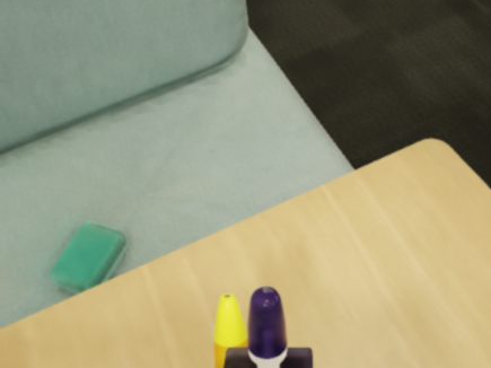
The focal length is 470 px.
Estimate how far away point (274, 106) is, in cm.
75.9
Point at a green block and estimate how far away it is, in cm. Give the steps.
Location: (93, 248)
Edge pixels: (68, 291), (110, 228)
Size in the image = √((110 - 68)² + (291 - 228)²) = 76 px
Real size ≈ 9.5 cm
Depth = focal length × real size / size in the image = 470 × 9.5 / 76 = 58.8 cm
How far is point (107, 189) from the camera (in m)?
0.683
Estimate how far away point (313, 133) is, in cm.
73.5
